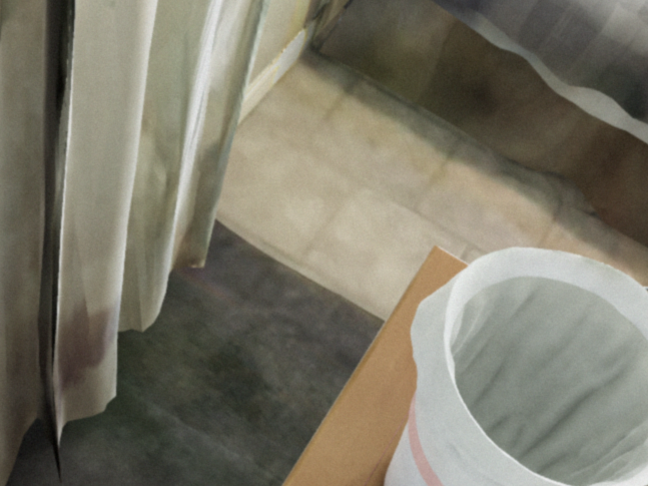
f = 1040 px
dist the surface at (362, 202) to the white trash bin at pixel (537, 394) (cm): 146
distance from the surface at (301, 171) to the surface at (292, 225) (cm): 17
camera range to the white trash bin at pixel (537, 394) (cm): 108
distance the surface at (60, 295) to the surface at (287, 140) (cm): 114
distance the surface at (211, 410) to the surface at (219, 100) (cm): 67
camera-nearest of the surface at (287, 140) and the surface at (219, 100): surface at (219, 100)
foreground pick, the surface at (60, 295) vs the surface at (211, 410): surface at (60, 295)
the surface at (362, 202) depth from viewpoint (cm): 252
